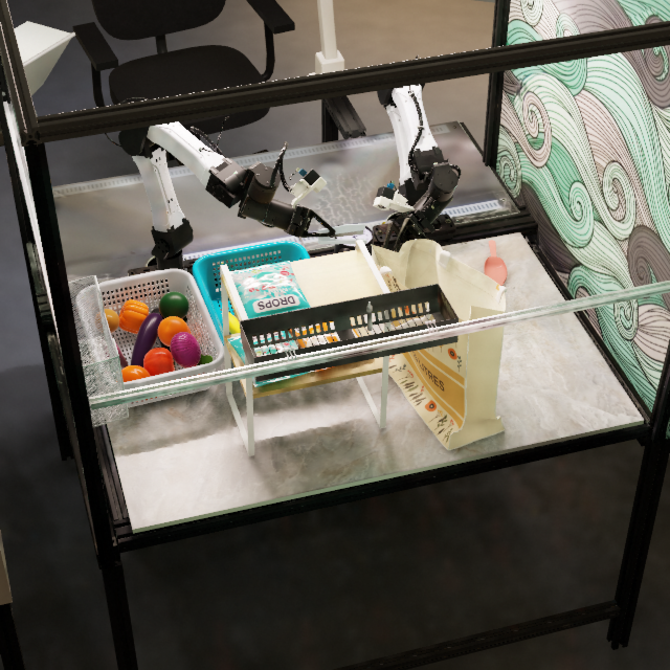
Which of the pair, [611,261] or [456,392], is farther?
[611,261]

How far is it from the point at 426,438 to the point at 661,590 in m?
1.018

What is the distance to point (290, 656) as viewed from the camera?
344.7 cm

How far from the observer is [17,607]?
11.684ft

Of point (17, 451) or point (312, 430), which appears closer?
point (312, 430)

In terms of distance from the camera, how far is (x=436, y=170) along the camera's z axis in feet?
10.329

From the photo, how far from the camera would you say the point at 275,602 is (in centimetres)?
357.4

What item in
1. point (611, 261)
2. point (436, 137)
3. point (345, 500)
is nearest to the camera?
point (345, 500)

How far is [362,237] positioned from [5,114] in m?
0.880

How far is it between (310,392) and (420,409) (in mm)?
244

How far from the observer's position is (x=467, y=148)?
3.783m

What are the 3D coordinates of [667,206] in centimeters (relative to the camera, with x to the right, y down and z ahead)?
(66.9, -25.8, 283.4)

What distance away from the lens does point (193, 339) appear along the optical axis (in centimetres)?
305.4

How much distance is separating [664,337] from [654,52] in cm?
59.3

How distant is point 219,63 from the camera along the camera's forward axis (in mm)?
4687

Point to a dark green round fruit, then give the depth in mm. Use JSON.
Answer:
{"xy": [166, 305], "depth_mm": 3144}

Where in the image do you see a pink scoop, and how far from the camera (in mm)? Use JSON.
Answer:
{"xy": [499, 268], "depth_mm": 3380}

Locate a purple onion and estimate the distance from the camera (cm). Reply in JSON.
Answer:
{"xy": [186, 355], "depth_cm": 303.2}

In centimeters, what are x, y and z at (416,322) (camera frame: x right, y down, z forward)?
(16.5, -2.5, 286.9)

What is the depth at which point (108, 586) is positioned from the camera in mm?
2782
